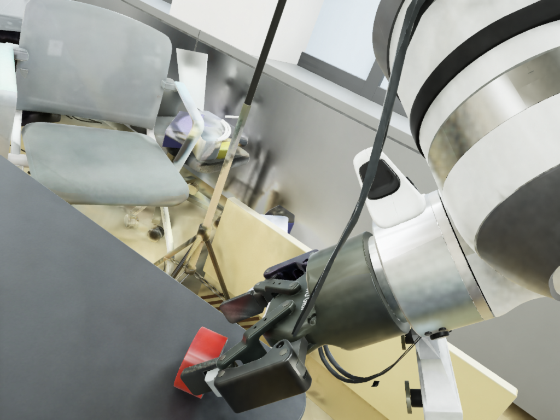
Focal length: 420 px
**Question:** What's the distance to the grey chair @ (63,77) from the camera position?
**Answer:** 53.1in.

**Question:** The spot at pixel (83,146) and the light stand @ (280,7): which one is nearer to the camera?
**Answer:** The light stand @ (280,7).

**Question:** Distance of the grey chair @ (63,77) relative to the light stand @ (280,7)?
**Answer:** 31.5in.

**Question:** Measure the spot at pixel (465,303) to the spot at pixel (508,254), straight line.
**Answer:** 3.4in.

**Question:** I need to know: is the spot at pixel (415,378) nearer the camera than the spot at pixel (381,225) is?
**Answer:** No.

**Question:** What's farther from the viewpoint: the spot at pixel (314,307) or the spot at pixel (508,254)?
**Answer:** The spot at pixel (314,307).

